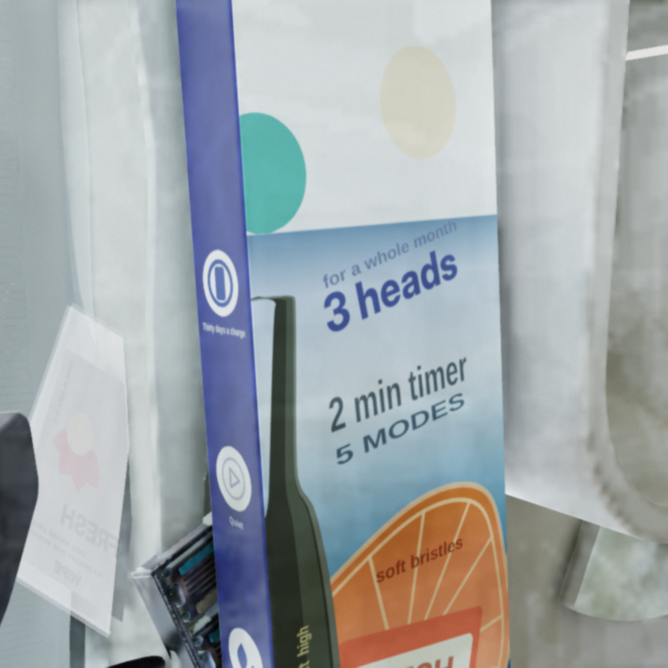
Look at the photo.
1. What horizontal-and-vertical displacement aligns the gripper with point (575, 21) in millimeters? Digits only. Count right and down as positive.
[+51, -31]
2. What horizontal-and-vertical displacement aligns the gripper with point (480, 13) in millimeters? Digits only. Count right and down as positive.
[+26, -33]
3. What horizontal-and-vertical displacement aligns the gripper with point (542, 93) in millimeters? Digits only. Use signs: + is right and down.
[+44, -13]
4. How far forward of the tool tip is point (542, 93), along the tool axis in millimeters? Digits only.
170
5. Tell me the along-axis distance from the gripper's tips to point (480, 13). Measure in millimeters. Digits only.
165
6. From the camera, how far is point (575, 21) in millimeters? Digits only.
257
